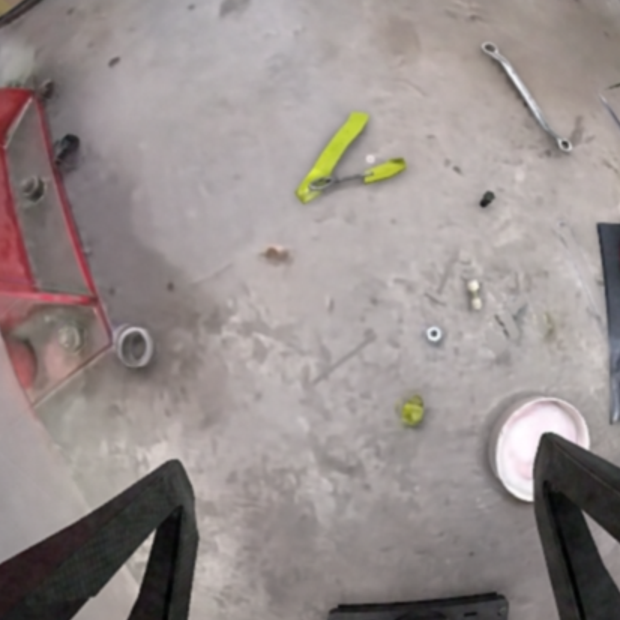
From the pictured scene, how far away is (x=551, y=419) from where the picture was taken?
1.163ft

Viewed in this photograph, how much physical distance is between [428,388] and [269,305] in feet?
0.575

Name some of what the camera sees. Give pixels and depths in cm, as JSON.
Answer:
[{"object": "small grey hollow cylinder", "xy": [147, 359], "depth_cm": 40.7}, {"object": "silver double ended wrench", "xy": [533, 108], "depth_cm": 39.1}]

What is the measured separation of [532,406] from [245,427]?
0.289 metres

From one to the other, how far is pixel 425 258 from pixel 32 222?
0.471m

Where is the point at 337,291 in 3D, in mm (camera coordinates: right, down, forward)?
(26, -18, 403)

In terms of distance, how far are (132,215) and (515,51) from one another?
1.632ft

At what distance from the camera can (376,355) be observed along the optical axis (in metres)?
0.392

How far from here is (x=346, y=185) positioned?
413mm

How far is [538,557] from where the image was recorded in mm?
346

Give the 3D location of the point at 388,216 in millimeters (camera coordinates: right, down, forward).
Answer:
(76, -94, 405)

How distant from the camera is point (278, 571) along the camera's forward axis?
0.381 m

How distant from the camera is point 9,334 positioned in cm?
43.2

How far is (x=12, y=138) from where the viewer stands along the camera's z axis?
467mm

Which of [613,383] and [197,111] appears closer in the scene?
[613,383]

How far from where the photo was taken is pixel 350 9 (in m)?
0.440

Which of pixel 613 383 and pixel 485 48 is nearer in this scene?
pixel 613 383

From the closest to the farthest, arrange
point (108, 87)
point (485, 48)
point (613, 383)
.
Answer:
point (613, 383) < point (485, 48) < point (108, 87)
